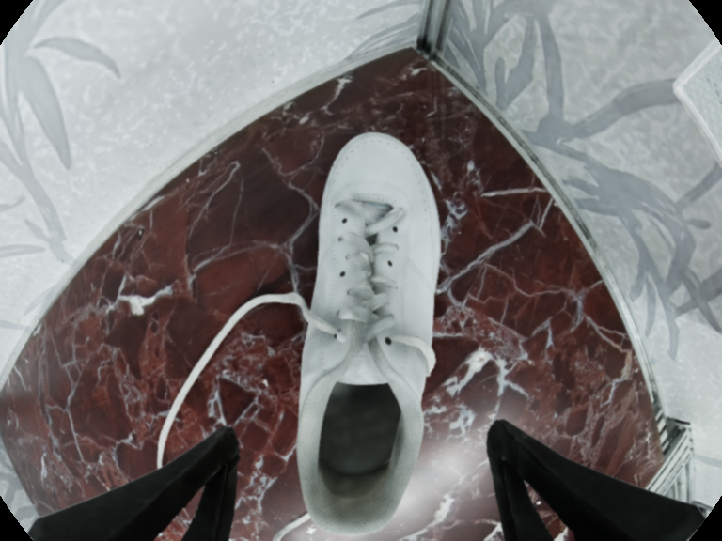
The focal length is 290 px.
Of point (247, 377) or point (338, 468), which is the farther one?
point (247, 377)

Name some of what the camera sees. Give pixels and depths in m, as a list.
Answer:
- white shoelace [335, 330]: 0.134 m
- white shoe [378, 435]: 0.188 m

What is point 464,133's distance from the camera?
272 mm

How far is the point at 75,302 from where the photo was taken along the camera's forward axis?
248 mm

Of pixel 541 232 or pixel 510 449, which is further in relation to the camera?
pixel 541 232

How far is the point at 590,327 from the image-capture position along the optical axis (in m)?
0.236

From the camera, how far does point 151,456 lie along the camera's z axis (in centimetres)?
21.8

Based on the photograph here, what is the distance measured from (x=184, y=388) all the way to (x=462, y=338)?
0.261 meters

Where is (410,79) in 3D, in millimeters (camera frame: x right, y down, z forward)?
(57, -221, 286)

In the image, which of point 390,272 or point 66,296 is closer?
point 390,272

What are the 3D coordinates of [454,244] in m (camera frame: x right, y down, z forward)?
(0.084, -0.023, 0.252)

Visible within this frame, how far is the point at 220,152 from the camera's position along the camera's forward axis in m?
0.273

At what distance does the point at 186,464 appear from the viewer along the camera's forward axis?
5.9 cm

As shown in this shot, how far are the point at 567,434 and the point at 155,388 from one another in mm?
428

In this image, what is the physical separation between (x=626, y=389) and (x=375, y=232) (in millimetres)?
346

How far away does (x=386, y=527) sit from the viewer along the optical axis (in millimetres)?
207

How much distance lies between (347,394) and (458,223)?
0.175 m

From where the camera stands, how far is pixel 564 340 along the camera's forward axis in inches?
9.27
